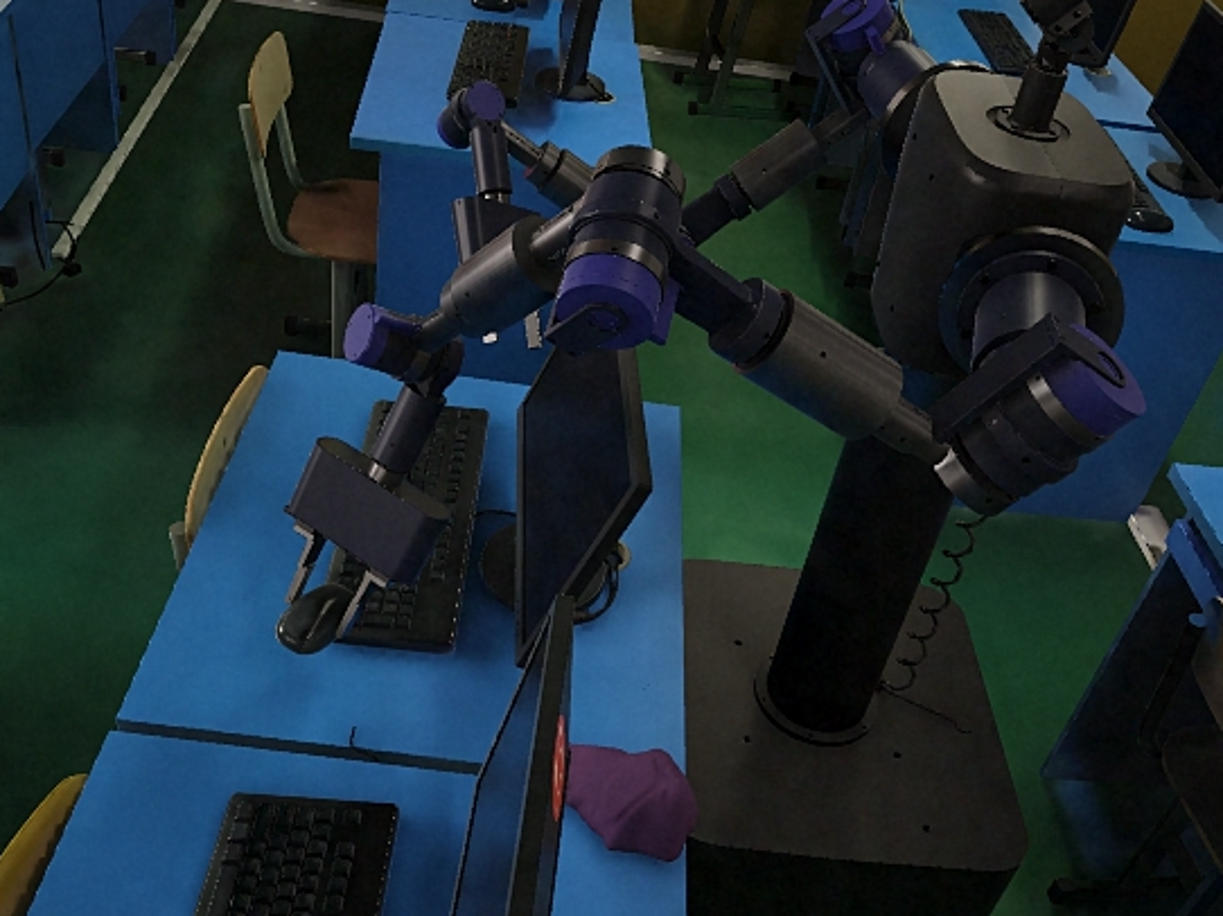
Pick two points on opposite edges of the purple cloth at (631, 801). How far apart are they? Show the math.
Real size ~ 9.7 cm
Edges: (628, 852), (635, 753)
Size in pixels = sqrt((635 - 628)**2 + (852 - 753)**2) = 99 px
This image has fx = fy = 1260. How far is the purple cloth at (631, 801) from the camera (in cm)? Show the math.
Depth = focal length * real size / size in pixels = 1260 * 9.7 / 99 = 123.5 cm
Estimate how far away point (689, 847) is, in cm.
173.1
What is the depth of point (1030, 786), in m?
2.414
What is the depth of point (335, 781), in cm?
128.7
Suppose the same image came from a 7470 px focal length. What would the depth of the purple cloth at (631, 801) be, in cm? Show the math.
Depth = focal length * real size / size in pixels = 7470 * 9.7 / 99 = 731.9 cm
